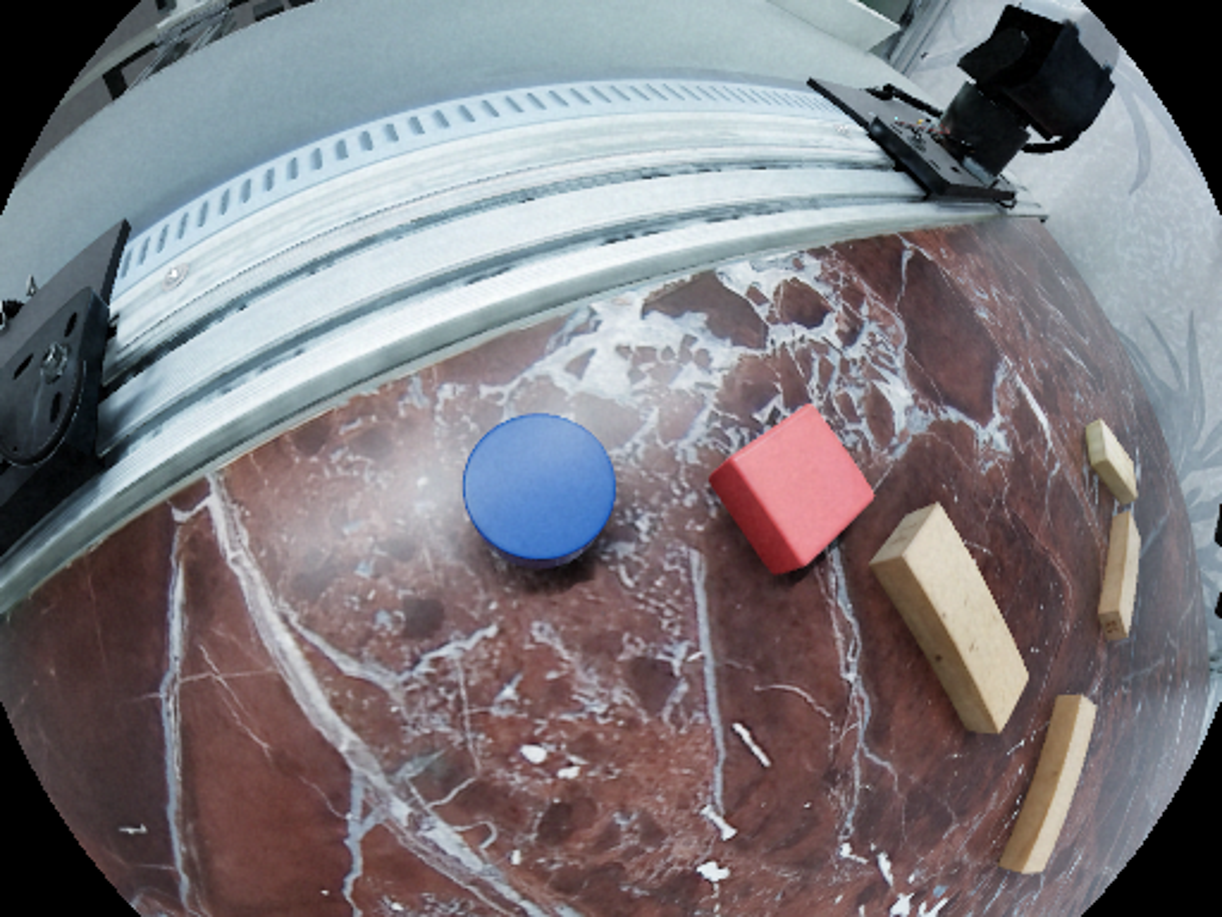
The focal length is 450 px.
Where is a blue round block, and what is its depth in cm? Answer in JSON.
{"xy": [562, 509], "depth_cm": 8.6}
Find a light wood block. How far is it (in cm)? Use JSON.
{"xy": [1122, 481], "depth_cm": 14.3}
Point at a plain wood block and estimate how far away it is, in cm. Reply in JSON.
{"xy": [943, 605], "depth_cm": 9.3}
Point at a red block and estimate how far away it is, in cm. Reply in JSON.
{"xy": [776, 478], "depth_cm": 9.6}
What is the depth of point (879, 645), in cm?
10.1
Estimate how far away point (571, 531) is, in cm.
8.5
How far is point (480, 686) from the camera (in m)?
0.085
